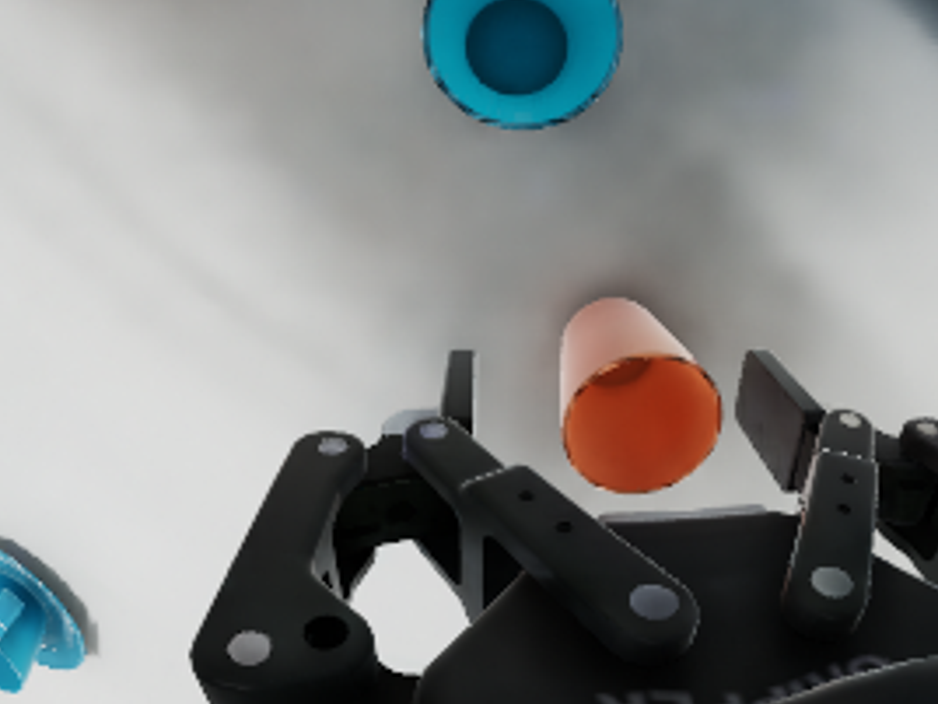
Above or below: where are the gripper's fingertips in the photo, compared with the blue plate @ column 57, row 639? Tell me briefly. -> In the photo, the gripper's fingertips are above the blue plate @ column 57, row 639.
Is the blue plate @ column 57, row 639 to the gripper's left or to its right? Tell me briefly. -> My answer: left.
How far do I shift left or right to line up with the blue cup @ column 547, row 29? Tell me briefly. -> 1.6 cm left, more or less.
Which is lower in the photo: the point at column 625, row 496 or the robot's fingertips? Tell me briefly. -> In the photo, the point at column 625, row 496 appears lower than the robot's fingertips.
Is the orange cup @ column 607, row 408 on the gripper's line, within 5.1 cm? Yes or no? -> yes
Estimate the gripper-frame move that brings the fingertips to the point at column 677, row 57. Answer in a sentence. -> The gripper should go 2.3 cm right, 8.4 cm up and 3.0 cm forward.
